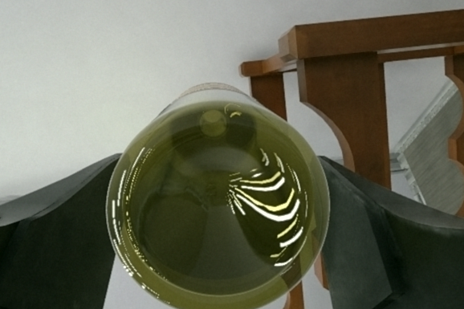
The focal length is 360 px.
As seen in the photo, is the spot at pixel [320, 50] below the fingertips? No
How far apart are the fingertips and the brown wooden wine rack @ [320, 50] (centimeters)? Around 6.9 cm
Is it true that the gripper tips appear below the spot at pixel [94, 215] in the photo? No
